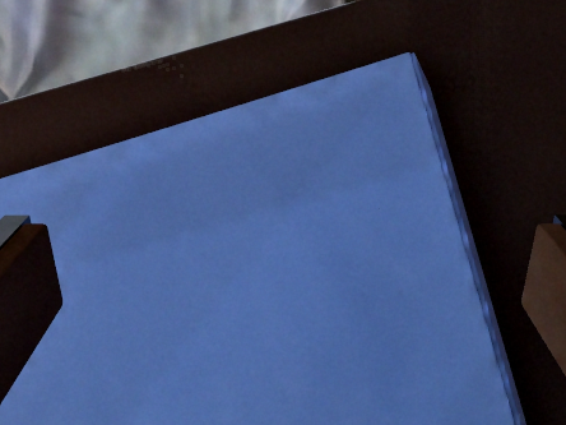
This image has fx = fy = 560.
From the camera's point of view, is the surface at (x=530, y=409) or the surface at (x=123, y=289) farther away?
The surface at (x=123, y=289)
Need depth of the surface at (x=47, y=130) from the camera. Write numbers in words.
Twenty-one centimetres
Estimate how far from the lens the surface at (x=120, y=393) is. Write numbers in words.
Fifteen centimetres
